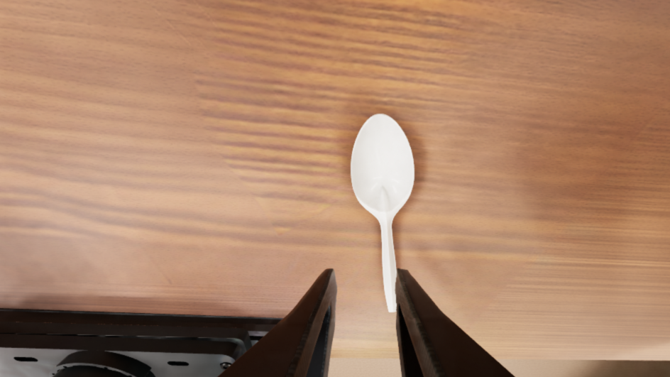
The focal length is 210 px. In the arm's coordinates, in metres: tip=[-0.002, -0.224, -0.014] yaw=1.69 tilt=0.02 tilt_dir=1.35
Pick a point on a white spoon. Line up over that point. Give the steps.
White spoon: pixel (386, 196)
Spot straight below the gripper: (363, 217)
Error right in the image ≈ 0.014 m
Error up in the image ≈ 0.018 m
Image right, in the arm's axes = (cos(yaw), sin(yaw)) = (cos(1.69), sin(1.69)) = (-0.119, 0.993)
Image up, in the arm's axes = (-sin(yaw), cos(yaw)) = (-0.993, -0.119)
Move = error right · image right + error up · image up = 0.014 · (-0.119, 0.993) + 0.018 · (-0.993, -0.119) = (-0.020, 0.012) m
New position = tip + move = (-0.002, -0.224) + (-0.020, 0.012) = (-0.022, -0.212) m
Length of the move = √((-0.020)² + 0.012²) = 0.023 m
Lined up to begin with (within 0.02 m)? 0.023 ≥ 0.02, so no
